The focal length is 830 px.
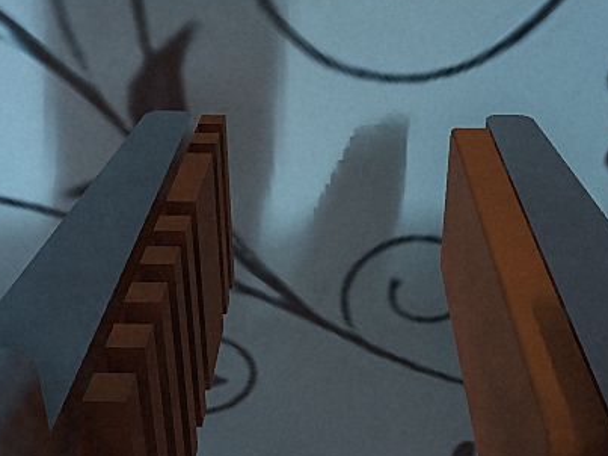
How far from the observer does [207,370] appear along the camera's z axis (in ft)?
0.20

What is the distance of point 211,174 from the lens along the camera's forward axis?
0.06 metres

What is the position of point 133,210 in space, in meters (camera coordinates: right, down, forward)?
(-0.011, -0.001, 0.055)

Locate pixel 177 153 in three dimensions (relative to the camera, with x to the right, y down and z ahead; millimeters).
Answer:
(-10, -6, 65)

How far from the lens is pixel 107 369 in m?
0.04

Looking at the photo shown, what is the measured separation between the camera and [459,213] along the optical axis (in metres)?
0.06

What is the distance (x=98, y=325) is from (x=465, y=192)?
0.03m

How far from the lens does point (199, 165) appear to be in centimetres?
6.1

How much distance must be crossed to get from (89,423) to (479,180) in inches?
1.32

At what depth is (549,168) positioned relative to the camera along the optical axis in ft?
0.20

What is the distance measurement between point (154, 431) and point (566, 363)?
22 mm

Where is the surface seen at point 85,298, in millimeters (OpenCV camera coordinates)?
(-12, 4, 46)

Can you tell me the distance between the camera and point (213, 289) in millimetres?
64

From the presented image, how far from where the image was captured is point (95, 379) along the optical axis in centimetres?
3.9

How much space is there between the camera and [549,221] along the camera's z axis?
5.4cm
